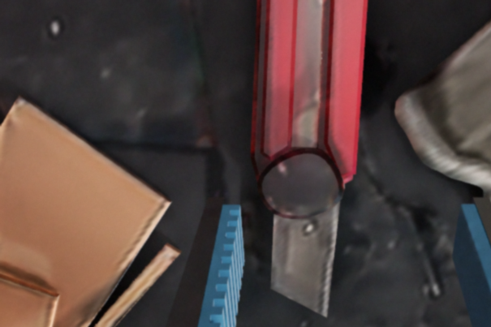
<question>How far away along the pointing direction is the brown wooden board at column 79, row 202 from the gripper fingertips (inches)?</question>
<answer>3 in</answer>
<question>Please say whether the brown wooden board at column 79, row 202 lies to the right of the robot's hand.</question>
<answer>no</answer>
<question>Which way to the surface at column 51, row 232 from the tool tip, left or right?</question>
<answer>left</answer>
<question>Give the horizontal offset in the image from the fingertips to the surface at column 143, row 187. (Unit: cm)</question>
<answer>left by 7 cm</answer>
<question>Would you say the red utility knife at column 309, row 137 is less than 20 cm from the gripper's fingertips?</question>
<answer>yes</answer>
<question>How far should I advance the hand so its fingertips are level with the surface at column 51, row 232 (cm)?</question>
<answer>6 cm</answer>
